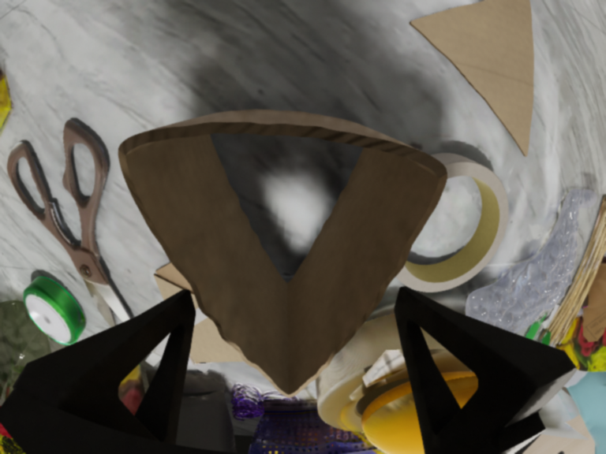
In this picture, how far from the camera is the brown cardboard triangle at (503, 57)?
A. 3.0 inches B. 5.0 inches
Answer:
B.
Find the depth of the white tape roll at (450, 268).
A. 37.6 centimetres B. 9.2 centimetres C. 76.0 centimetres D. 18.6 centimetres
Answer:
D.
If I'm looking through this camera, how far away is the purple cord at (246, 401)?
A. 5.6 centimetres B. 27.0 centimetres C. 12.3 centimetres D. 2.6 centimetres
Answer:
B.
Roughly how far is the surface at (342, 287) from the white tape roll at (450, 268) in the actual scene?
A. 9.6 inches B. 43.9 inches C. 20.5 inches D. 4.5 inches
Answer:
D.
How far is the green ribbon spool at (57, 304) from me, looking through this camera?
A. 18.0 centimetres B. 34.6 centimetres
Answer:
A.
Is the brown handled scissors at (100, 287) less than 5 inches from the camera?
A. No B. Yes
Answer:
A.
